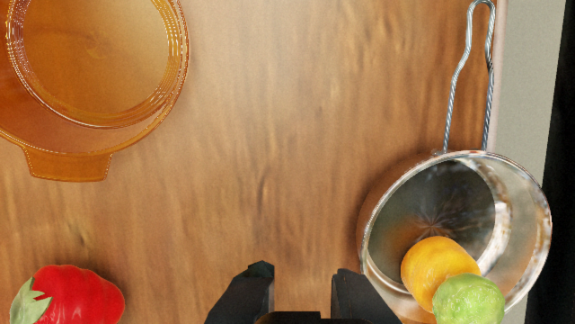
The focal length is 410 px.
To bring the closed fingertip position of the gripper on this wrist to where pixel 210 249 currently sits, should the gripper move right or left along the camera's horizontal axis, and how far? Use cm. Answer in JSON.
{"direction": "left", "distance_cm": 4.4}

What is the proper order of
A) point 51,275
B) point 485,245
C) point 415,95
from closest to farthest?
point 51,275 < point 415,95 < point 485,245

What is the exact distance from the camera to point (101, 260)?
0.676 ft

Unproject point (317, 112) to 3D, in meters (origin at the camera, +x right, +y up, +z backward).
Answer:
(0.015, 0.024, -0.201)

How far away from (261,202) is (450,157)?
9.2 cm

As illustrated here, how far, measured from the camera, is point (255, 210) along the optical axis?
210 mm

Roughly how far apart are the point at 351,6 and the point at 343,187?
0.288 ft

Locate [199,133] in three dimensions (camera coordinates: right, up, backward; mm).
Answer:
(-42, 14, -196)

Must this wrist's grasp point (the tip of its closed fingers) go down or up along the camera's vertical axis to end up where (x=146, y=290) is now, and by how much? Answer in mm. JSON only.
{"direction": "down", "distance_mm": 25}

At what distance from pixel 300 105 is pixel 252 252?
0.263 ft

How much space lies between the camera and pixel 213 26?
185mm

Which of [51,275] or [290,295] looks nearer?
[51,275]

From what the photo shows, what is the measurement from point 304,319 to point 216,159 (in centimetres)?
15.2

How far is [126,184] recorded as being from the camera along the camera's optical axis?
7.80 inches

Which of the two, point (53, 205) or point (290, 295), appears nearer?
point (53, 205)

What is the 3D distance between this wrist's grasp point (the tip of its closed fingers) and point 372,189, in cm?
9.4

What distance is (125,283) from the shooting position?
8.29 inches

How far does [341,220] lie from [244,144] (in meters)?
0.066

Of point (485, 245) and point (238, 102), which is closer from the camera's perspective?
point (238, 102)

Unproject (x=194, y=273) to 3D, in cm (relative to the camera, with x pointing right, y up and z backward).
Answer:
(-4.8, -5.8, -21.4)

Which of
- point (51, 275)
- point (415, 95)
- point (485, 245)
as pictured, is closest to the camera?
point (51, 275)

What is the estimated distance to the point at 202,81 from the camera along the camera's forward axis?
0.191 m

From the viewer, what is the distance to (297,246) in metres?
0.218

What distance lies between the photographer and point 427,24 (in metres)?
0.197

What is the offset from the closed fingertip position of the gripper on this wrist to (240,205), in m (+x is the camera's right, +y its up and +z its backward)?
(-0.028, 0.019, -0.082)

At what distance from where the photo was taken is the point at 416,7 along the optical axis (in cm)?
19.5

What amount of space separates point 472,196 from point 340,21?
0.117 metres
